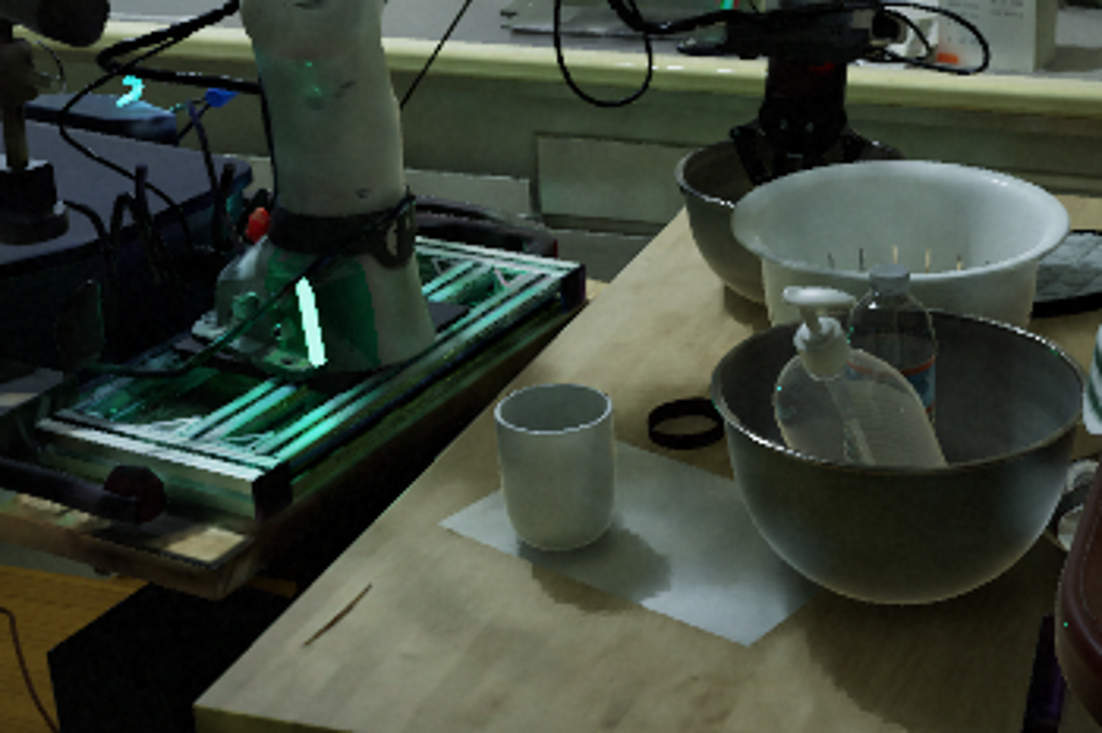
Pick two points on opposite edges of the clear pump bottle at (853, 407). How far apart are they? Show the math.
Real size ≈ 9.4 cm
Opposite edges: (775, 407), (925, 407)
Size in the image = 925 − 775 = 150 px
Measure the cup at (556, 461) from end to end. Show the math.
Real size ≈ 12.1 cm
Opposite edges: (552, 383), (561, 550)
Size in the image = √((561 − 552)² + (550 − 383)²) = 167 px
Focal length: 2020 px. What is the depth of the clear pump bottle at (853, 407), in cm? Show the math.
Depth = focal length × real size ÷ size in the image = 2020 × 9.4 ÷ 150 = 126.6 cm
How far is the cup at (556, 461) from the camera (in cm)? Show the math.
Depth = focal length × real size ÷ size in the image = 2020 × 12.1 ÷ 167 = 146.4 cm
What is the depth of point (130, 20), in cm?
285.3
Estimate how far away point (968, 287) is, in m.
1.510
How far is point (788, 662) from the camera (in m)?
1.297
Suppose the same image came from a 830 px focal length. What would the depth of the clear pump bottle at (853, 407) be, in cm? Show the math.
Depth = focal length × real size ÷ size in the image = 830 × 9.4 ÷ 150 = 52.0 cm
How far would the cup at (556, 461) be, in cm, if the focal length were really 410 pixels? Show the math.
Depth = focal length × real size ÷ size in the image = 410 × 12.1 ÷ 167 = 29.7 cm
